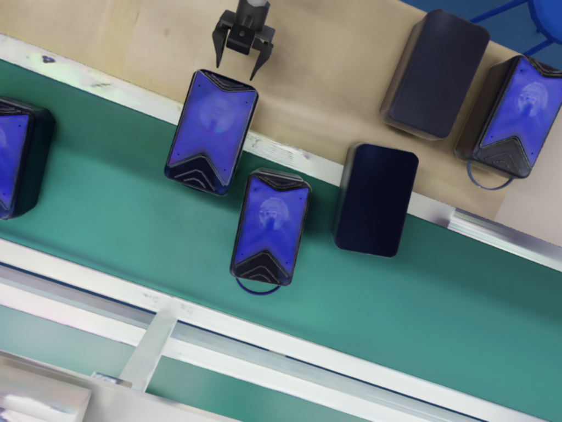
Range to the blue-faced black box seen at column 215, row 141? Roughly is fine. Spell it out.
Eighty-two centimetres.
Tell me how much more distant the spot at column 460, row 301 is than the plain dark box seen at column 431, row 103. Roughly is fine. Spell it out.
Nineteen centimetres.
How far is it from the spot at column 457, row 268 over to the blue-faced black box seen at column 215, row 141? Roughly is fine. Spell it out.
Sixty-six centimetres.
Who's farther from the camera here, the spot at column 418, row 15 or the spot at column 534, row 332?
The spot at column 534, row 332.
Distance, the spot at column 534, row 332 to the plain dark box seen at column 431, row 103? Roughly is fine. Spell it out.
Sixty-seven centimetres.
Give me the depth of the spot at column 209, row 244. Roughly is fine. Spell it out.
Ninety-six centimetres.
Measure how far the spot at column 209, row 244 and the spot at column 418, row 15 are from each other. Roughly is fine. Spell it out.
Seventy centimetres.
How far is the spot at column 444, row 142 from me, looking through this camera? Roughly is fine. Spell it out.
Ninety-five centimetres.
